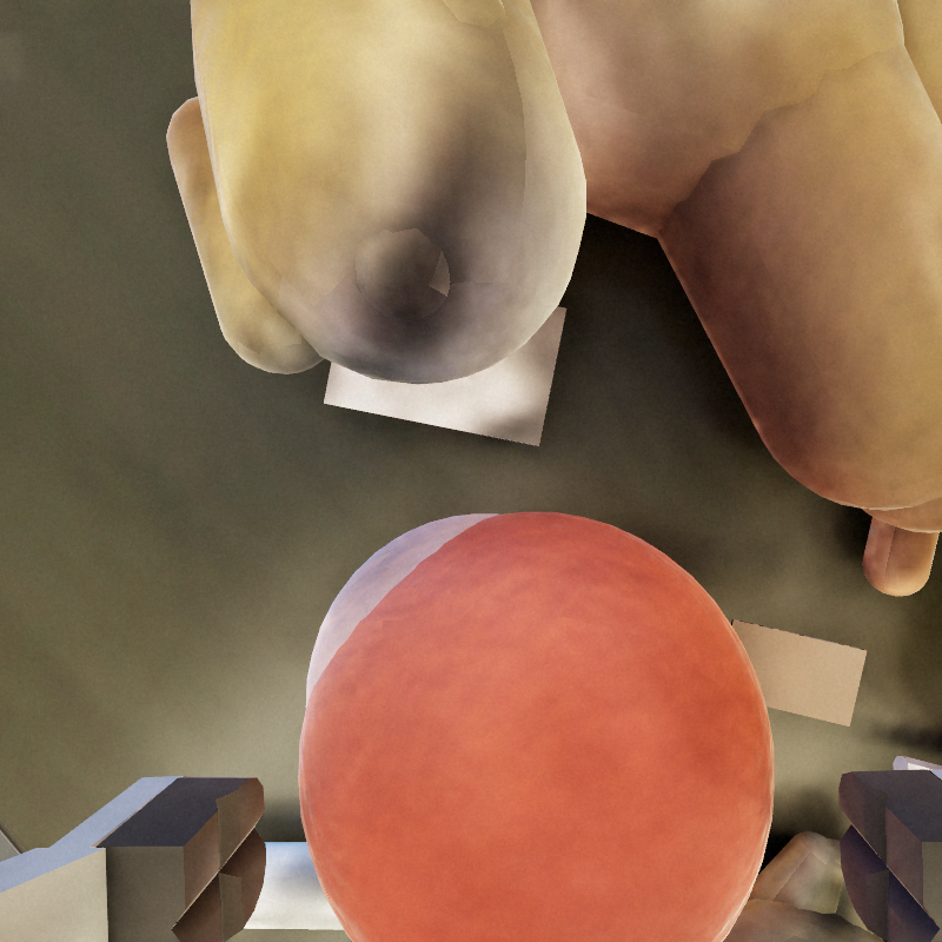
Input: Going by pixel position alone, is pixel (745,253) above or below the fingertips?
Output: Above
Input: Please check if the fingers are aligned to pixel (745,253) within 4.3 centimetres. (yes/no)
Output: No
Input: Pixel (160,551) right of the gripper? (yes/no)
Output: No
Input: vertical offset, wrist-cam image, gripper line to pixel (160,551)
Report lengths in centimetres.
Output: Up: 2.8 centimetres
